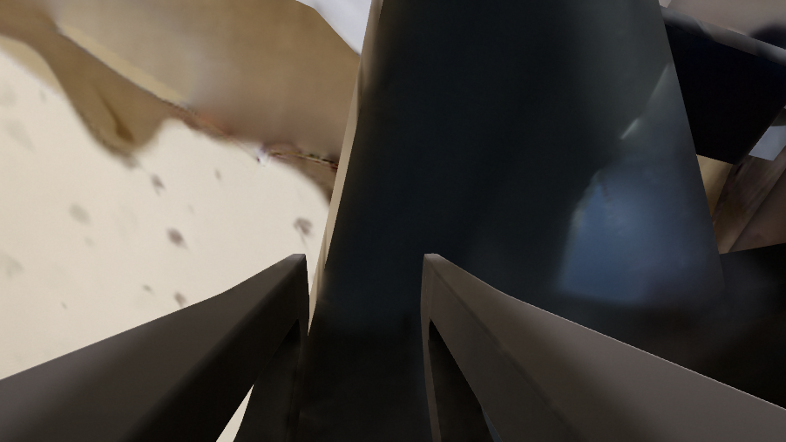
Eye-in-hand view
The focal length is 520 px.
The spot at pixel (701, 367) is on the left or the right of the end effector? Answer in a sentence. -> Relative to the gripper, the spot at pixel (701, 367) is on the right.
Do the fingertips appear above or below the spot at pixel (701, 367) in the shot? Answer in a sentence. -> The fingertips appear above the spot at pixel (701, 367) in the shot.
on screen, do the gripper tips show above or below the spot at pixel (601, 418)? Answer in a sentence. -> The gripper tips appear above the spot at pixel (601, 418) in the photo.
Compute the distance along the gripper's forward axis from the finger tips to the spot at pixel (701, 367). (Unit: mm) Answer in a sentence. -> Along the gripper's pointing direction, the spot at pixel (701, 367) lies ahead of the fingertips by 77 mm.
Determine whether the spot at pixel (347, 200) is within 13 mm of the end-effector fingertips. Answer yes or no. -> no
